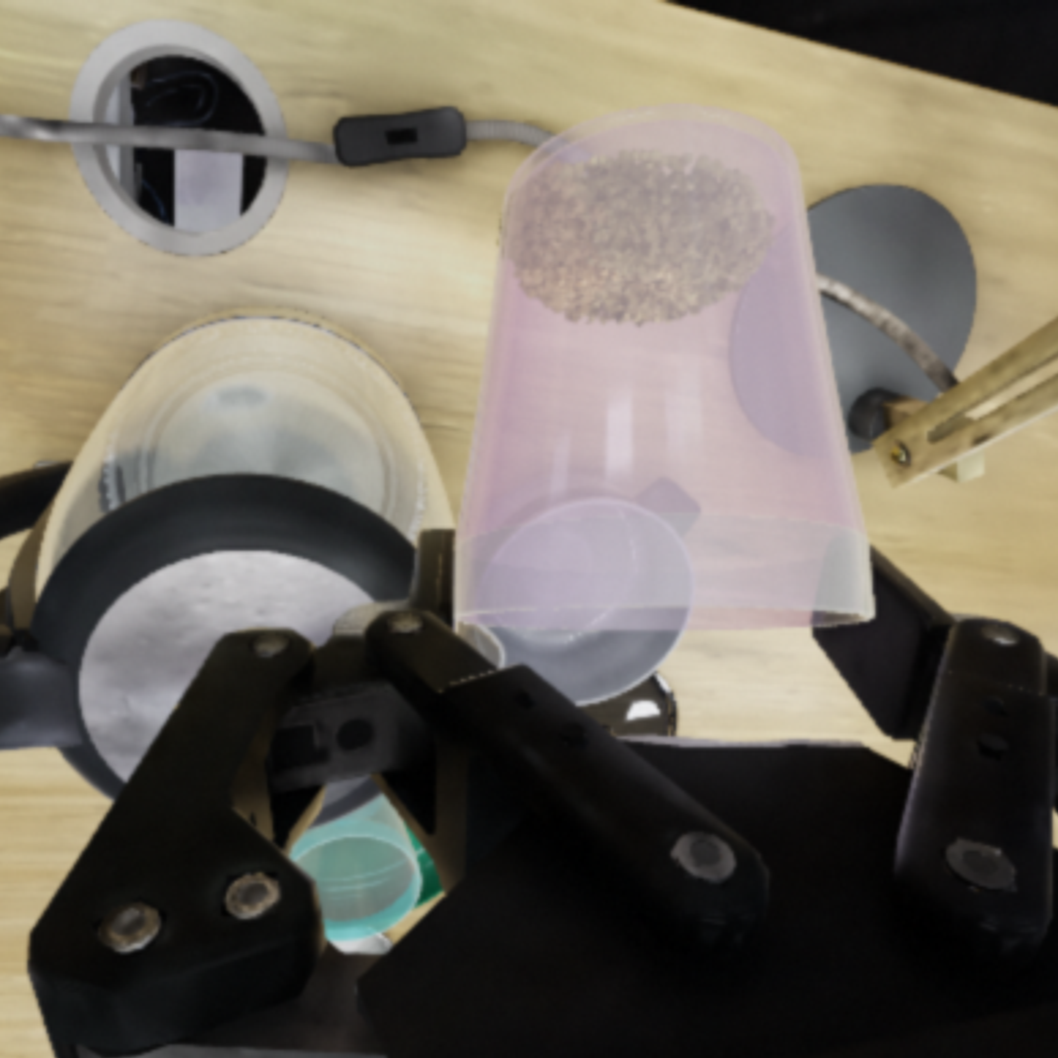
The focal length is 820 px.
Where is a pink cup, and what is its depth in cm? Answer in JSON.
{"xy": [606, 486], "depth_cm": 12.1}
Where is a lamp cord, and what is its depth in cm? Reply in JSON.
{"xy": [410, 137], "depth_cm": 37.2}
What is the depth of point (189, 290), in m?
0.397
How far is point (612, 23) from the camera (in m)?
0.383
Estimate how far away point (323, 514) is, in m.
0.220
